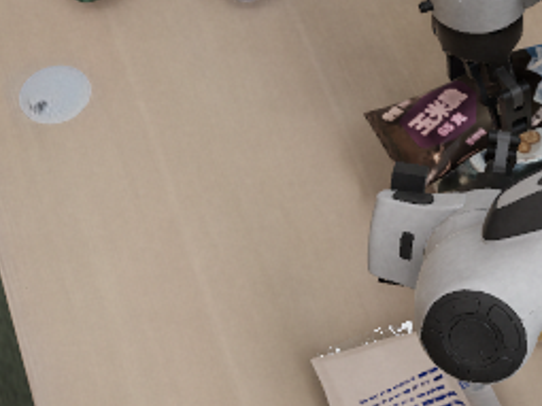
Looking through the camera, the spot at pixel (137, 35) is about 171 centimeters away.
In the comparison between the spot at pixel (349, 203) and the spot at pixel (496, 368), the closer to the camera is the spot at pixel (496, 368).
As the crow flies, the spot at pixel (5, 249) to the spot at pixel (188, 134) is 21 centimeters.
